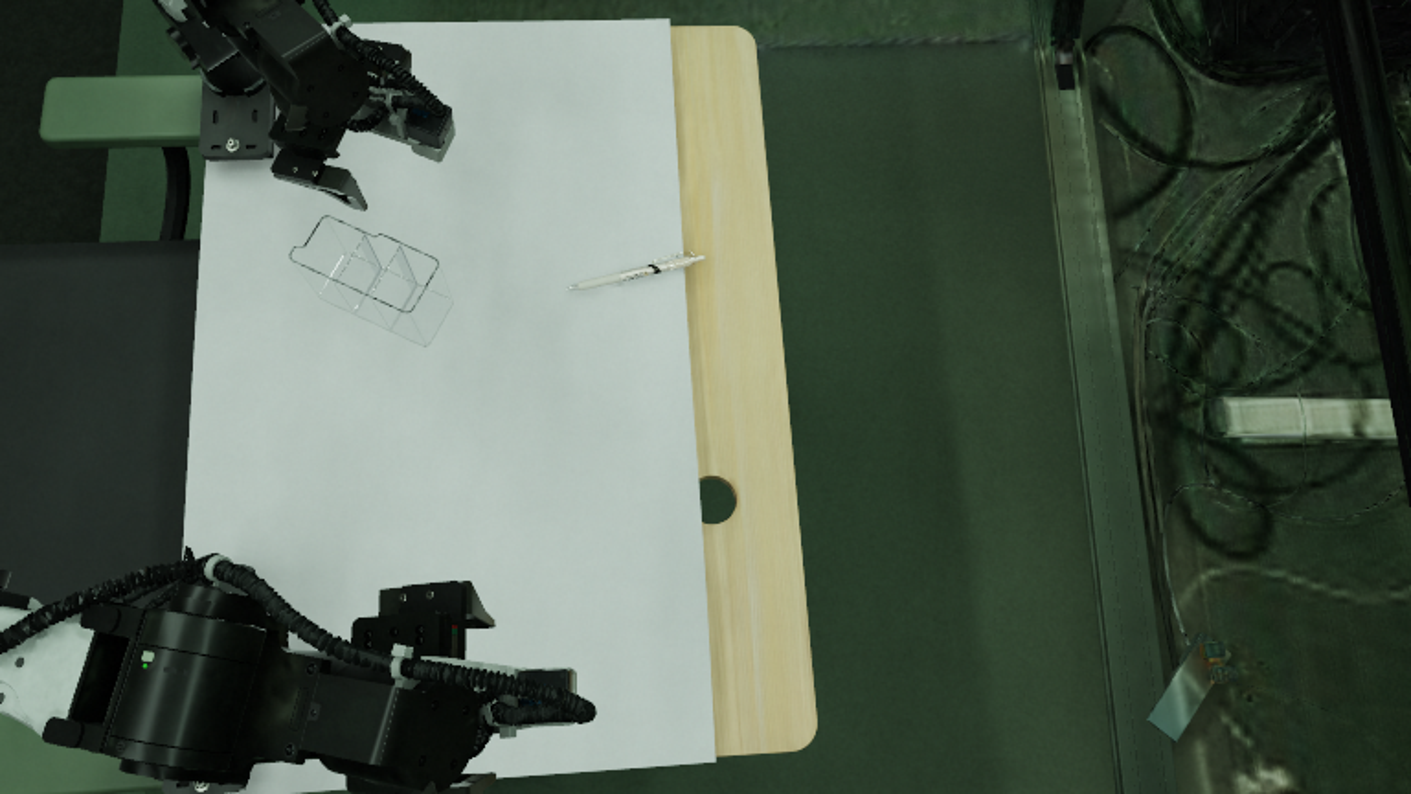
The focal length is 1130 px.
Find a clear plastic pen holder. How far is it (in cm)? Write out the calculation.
Location: (412, 280)
Endpoints: (304, 244), (450, 311)
Size in the image = sqrt((450 - 304)**2 + (311 - 244)**2) = 161 px
Actual size ~ 15.2 cm
Distance = focal length * actual size / size in the image = 1130 * 15.2 / 161 = 106.7 cm
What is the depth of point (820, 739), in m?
1.679
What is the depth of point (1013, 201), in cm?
197.0
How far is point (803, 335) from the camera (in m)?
1.868
